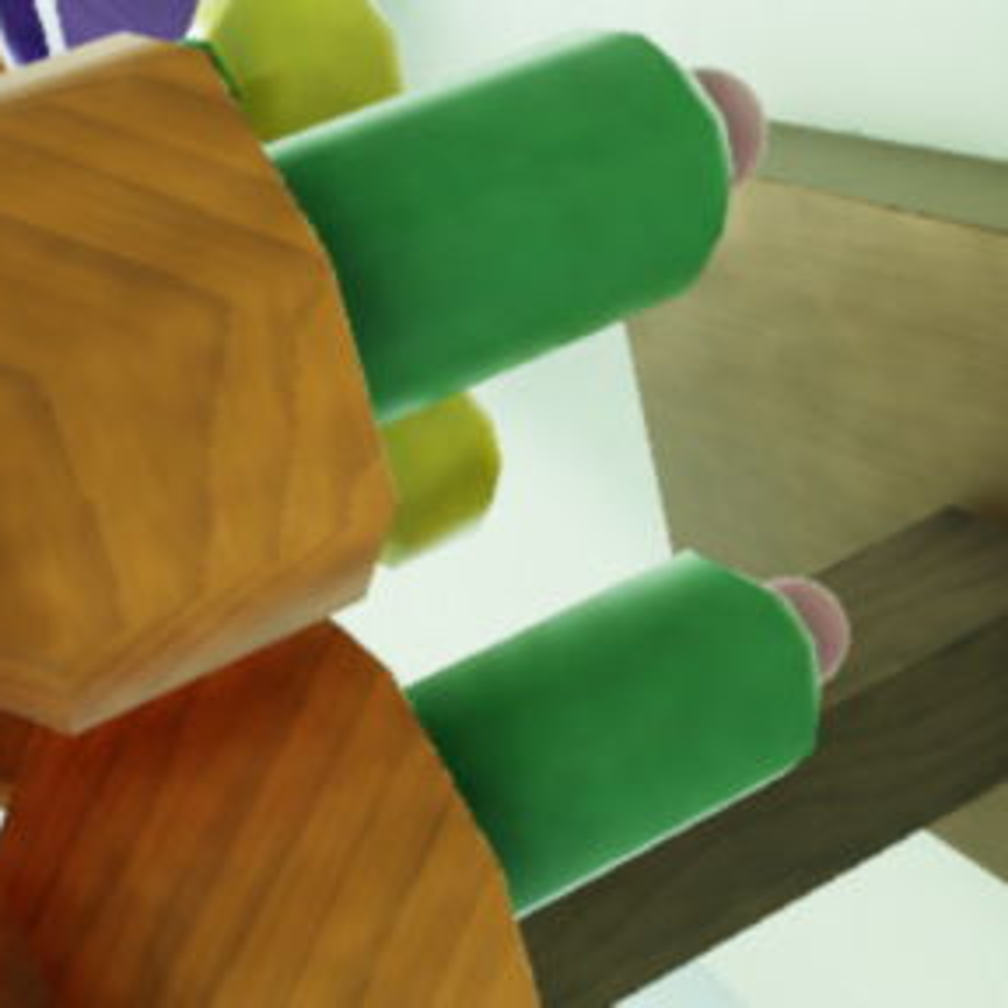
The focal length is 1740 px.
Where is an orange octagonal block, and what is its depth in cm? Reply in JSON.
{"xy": [43, 330], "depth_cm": 9.8}
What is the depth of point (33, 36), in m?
0.43
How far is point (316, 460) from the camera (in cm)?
10.6
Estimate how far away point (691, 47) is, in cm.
26.4
